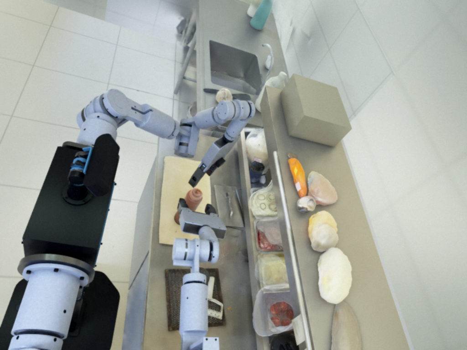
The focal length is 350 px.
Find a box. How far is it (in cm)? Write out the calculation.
Pixel: (313, 121)
Edge pixels: (281, 101), (350, 123)
Size in pixels = √((350 - 281)² + (123 - 101)²) = 72 px
Real size ≈ 33.6 cm
Depth = focal length · real size / size in pixels = 350 · 33.6 / 72 = 163.3 cm
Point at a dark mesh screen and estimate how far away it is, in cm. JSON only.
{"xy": [168, 301], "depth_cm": 139.9}
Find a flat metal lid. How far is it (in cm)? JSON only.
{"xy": [228, 207], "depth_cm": 178.9}
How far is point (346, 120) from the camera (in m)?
1.57
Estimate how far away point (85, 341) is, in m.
1.76
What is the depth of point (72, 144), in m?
1.01
